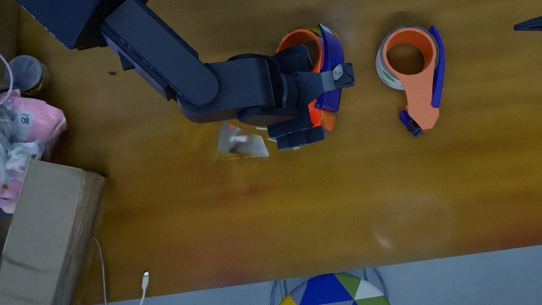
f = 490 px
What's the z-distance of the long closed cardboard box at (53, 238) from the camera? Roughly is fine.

0.69 meters

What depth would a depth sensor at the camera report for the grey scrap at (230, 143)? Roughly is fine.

0.78 meters

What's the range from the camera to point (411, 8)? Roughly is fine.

0.78 meters

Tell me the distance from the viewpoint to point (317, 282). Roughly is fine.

1.06 meters

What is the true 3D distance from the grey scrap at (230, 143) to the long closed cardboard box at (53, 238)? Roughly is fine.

0.29 meters

